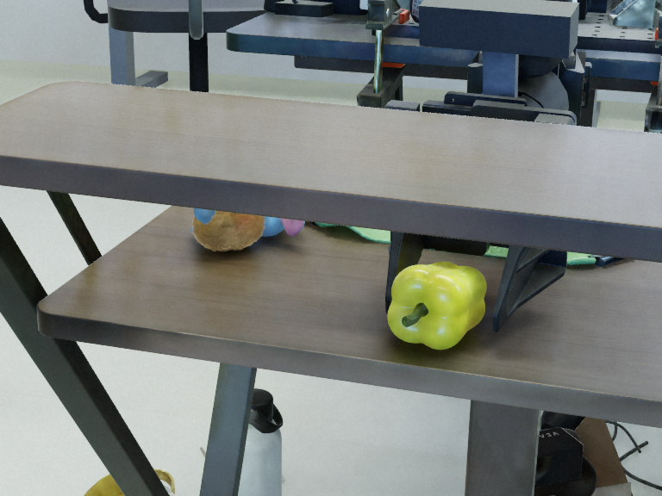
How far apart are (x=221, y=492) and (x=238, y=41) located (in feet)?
1.449

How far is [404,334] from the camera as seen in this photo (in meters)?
0.673

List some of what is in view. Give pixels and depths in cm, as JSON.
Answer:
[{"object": "yellow bell pepper", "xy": [438, 287], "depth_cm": 65.6}]

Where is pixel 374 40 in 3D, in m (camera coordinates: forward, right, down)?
(1.164, 0.042, -0.201)

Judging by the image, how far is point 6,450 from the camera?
1.944 m

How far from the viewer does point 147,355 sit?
2.287 m

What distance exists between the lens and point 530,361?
66.4cm

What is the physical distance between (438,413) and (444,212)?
1598 mm

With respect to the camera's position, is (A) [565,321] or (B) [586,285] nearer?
(A) [565,321]

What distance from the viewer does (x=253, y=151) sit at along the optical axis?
58.3 centimetres

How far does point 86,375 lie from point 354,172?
329 millimetres

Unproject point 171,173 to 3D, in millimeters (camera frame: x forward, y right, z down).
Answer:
(549, -73, -34)

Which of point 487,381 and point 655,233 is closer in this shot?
point 655,233

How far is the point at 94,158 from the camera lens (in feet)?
1.865

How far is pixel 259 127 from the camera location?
62.4 cm

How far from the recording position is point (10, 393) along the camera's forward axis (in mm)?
2130

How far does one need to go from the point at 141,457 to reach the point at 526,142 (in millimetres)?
444

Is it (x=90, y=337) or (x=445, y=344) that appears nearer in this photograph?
(x=445, y=344)
